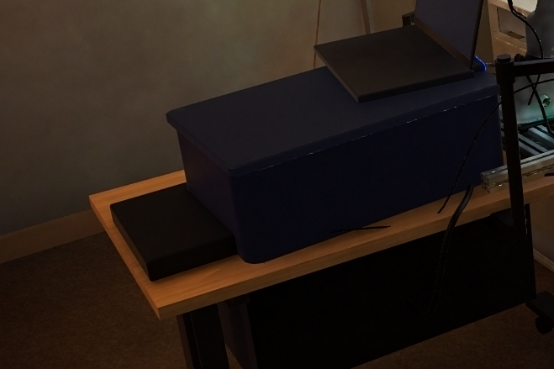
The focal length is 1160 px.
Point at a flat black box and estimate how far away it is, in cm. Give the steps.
Location: (148, 222)
Opposite edges: (127, 244), (215, 216)
Size in the image = √((215 - 127)² + (244 - 216)²) = 92 px
Real size ≈ 18.7 cm
Depth = focal length · real size / size in the image = 1160 · 18.7 / 92 = 235.8 cm
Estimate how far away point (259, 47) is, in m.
4.41
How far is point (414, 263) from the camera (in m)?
2.58
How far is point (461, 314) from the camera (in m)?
2.68
